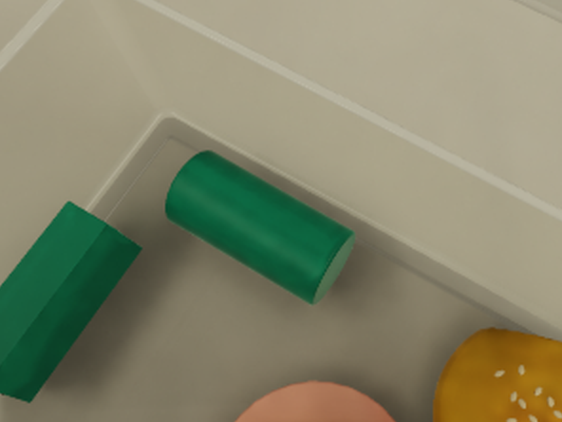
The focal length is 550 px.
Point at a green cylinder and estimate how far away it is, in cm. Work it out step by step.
Pixel: (297, 248)
Opposite edges: (176, 175), (339, 272)
Size in pixels = sqrt((339 - 176)**2 + (272 - 175)**2) = 190 px
Real size ~ 6.3 cm
Depth = focal length * real size / size in pixels = 550 * 6.3 / 190 = 18.2 cm
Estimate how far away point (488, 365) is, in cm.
17.8
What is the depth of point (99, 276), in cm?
18.2
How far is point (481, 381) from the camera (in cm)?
17.6
